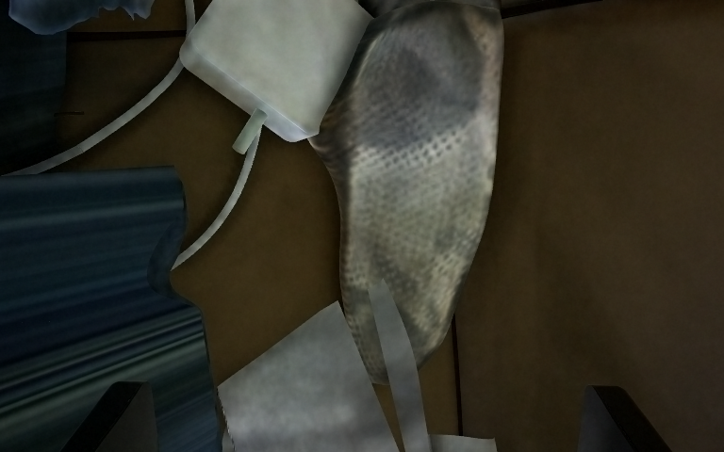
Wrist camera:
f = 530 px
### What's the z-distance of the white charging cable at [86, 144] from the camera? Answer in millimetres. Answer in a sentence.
The camera sees the white charging cable at [86, 144] at a depth of 234 millimetres.

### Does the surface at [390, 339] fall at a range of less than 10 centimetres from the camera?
No.

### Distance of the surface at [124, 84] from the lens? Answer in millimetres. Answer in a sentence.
The range from the camera to the surface at [124, 84] is 253 millimetres.

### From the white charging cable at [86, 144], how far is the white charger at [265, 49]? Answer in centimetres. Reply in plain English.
Straight-line distance, the white charging cable at [86, 144] to the white charger at [265, 49]: 9.0 centimetres.

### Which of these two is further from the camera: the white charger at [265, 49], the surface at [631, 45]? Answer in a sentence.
In this photo, of the white charger at [265, 49] and the surface at [631, 45], the more distant one is the white charger at [265, 49].

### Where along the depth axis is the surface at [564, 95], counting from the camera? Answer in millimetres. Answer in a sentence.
Along the camera's viewing axis, the surface at [564, 95] is 228 millimetres out.

